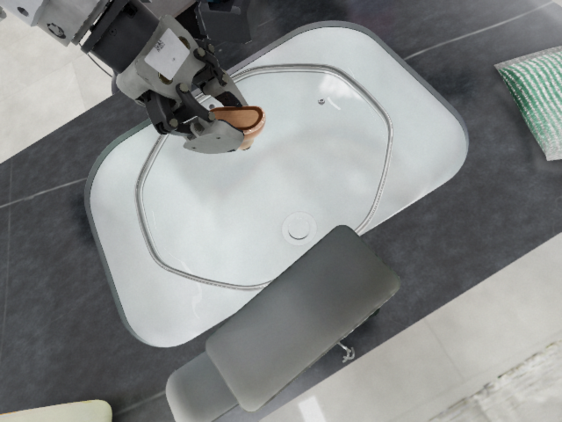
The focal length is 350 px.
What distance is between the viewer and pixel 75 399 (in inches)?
14.38

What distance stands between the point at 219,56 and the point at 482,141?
1.196 feet

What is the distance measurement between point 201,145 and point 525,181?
0.324m

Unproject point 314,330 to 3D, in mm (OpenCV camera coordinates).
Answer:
(16, 58, 169)

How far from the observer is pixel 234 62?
493mm

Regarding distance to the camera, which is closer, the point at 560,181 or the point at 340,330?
the point at 340,330

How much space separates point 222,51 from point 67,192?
0.964 feet

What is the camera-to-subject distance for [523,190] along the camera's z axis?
0.344 meters

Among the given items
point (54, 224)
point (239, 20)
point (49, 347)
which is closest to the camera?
point (239, 20)

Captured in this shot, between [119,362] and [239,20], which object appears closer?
[239,20]

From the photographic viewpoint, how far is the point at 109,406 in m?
0.347

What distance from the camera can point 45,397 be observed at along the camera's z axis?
1.224 ft

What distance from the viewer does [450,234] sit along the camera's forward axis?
1.129 feet

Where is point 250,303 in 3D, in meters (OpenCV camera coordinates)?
(-0.016, 0.048, 0.180)

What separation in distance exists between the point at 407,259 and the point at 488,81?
0.231 metres

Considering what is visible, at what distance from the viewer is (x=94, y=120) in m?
0.512

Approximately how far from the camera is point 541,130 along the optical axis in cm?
34.5

